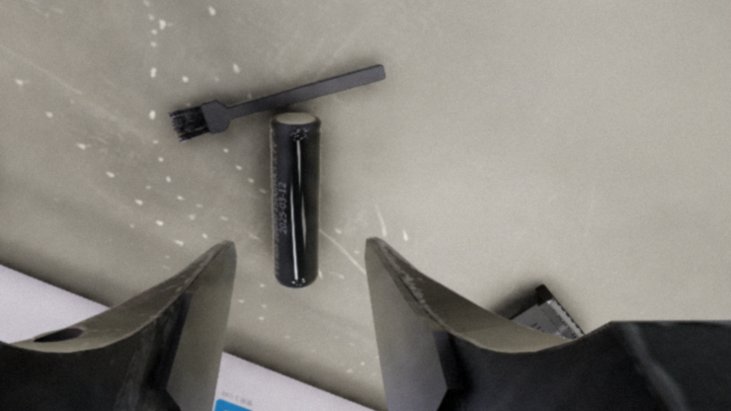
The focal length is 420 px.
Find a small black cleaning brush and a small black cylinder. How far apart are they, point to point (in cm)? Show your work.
Small black cleaning brush: pixel (218, 115), depth ≈ 15.4 cm
Small black cylinder: pixel (287, 197), depth ≈ 14.9 cm
Gap in the image plane ≈ 3.9 cm
Depth gap = 15.4 − 14.9 = 0.5 cm
Straight-line distance = √(gap in the image plane² + depth gap²) = √(3.9² + 0.5²) = 3.9 cm
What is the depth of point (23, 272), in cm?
17.9
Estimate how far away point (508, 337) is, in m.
0.064
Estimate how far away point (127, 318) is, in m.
0.077
